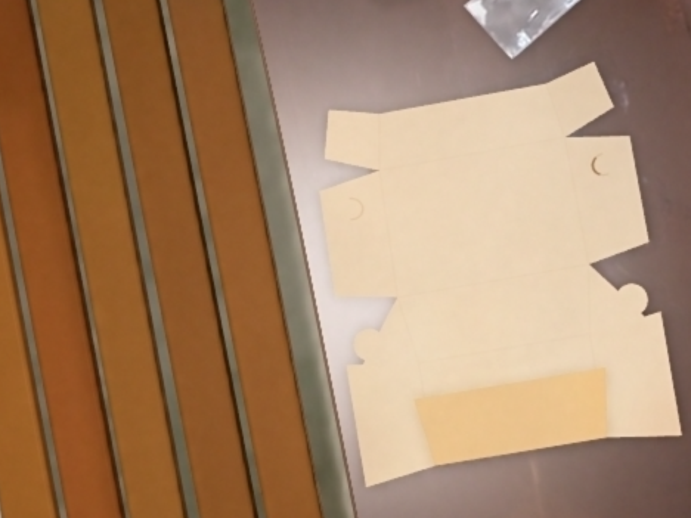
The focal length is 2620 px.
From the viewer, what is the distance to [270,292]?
2003mm

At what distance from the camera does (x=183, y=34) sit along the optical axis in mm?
2024

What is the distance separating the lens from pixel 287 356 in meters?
1.999

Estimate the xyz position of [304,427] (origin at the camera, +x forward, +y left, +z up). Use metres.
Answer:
(1.998, 0.031, -0.128)

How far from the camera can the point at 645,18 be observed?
5.535 ft

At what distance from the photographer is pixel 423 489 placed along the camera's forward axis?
67.09 inches

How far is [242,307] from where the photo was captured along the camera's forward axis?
2007 millimetres

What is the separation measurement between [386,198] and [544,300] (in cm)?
12.3

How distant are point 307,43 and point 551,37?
161mm

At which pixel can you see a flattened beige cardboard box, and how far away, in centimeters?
(455, 230), 170.4 centimeters

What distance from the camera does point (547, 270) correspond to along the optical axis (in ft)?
5.549

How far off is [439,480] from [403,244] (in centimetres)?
15.5

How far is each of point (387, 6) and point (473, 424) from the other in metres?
0.279

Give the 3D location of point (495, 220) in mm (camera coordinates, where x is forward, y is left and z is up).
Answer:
(1699, -97, 25)

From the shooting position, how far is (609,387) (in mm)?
1680
